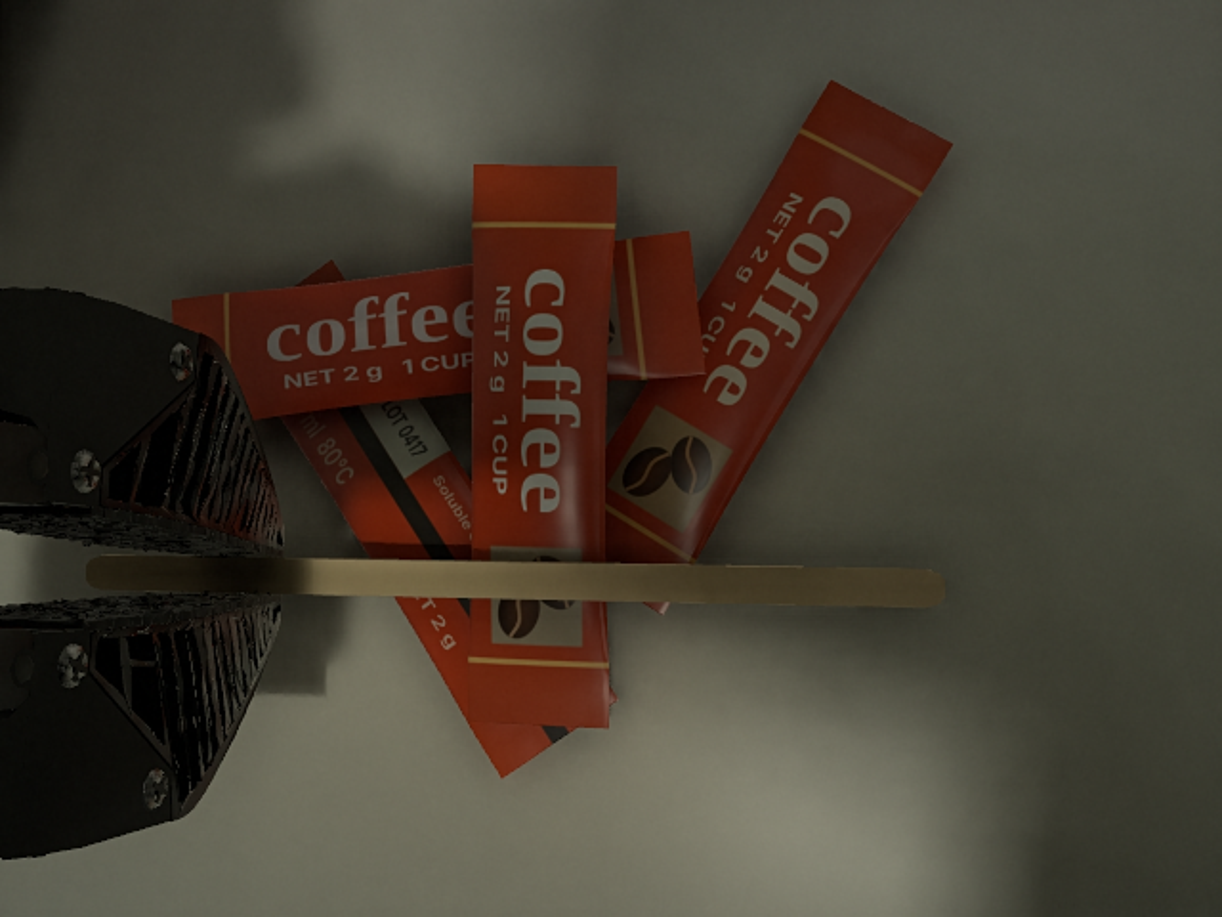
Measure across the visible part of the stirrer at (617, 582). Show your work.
Real size ≈ 13.9 cm
Endpoints: (86, 573), (944, 588)
Apparent size = √((944 − 86)² + (588 − 573)²) = 858 px
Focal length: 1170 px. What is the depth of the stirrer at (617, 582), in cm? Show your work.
Depth = focal length × real size ÷ apparent size = 1170 × 13.9 ÷ 858 = 19.0 cm
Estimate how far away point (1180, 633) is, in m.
0.20
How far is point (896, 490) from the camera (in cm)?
20.4
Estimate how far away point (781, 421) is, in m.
0.21
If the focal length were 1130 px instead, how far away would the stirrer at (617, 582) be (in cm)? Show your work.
Depth = focal length × real size ÷ apparent size = 1130 × 13.9 ÷ 858 = 18.3 cm
